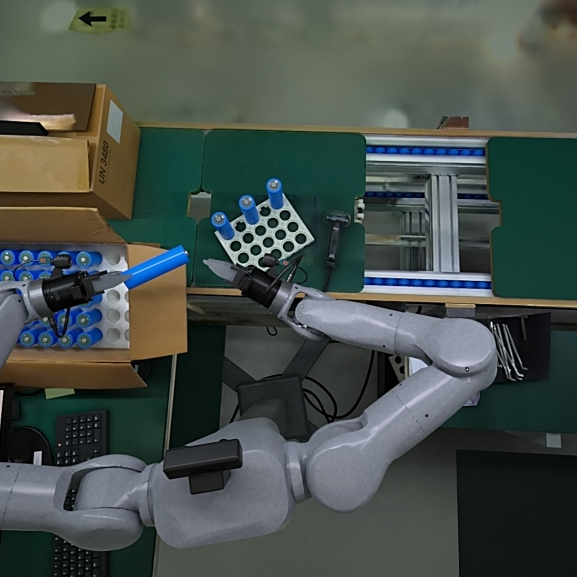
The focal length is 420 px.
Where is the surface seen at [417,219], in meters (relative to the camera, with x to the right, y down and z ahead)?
(0.530, -0.282, 1.729)

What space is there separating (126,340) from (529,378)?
3.643 ft

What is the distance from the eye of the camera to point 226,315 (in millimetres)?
1655

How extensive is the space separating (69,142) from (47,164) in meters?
0.080

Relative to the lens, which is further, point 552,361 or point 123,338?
point 552,361

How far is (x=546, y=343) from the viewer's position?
1192 mm

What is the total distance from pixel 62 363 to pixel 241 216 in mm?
606

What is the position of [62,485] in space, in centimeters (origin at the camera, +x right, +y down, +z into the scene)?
(-35.7, 31.1, 67.9)

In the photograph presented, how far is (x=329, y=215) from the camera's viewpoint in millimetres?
1174

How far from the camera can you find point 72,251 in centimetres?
109.4

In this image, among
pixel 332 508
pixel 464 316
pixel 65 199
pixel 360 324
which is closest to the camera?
pixel 332 508

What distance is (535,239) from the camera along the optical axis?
3.974 feet

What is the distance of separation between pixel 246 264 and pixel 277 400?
66.1 cm

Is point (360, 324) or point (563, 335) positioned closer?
point (360, 324)

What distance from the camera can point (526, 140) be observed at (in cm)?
126.1

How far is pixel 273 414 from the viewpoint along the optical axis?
1227 millimetres

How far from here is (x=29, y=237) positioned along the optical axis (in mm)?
995
